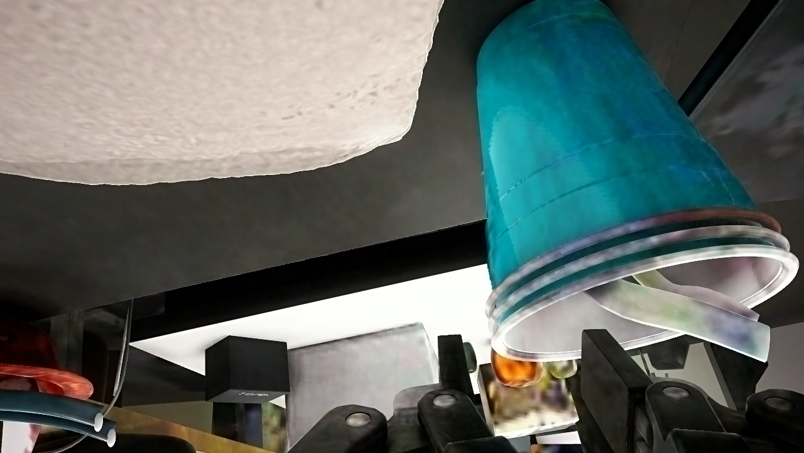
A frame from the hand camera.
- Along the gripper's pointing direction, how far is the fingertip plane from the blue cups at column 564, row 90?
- That'd be 37 millimetres.
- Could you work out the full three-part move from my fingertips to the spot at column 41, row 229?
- 235 millimetres left, 9 millimetres up and 143 millimetres forward, gripper frame.
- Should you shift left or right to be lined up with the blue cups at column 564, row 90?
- Pretty sure it's right.
